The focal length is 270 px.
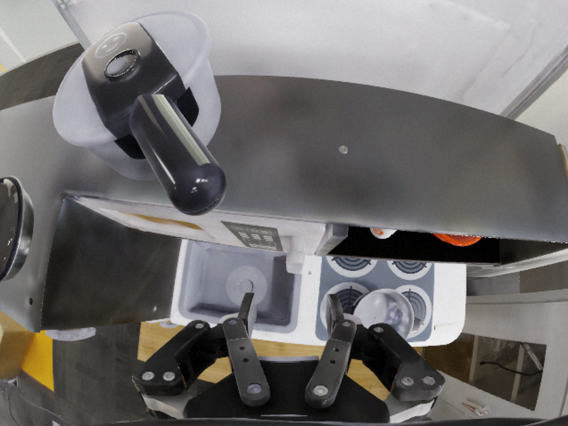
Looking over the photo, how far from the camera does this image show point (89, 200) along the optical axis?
8.97 inches

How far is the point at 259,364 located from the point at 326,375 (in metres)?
0.030

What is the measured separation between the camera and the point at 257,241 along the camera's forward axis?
29.3 cm

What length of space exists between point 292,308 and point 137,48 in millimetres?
504

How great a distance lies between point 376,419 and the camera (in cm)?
7.8

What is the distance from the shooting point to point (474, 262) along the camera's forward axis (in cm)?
33.7

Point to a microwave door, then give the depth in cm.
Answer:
(198, 228), 32.4 cm

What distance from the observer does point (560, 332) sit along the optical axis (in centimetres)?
37.1

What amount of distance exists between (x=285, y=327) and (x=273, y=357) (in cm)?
42.9

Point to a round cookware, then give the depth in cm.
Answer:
(20,249), 18.1 cm

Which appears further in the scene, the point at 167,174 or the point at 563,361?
the point at 563,361

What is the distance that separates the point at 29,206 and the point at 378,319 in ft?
1.972

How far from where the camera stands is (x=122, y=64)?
120mm

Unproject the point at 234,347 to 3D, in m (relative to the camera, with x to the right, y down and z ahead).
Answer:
(-0.024, 0.064, 0.118)

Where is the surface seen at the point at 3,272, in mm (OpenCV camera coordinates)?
(-279, 60, 163)

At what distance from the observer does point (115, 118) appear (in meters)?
0.121

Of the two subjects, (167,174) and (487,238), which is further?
(487,238)

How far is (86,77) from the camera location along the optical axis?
0.406 ft

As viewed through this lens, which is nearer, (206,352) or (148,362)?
(148,362)
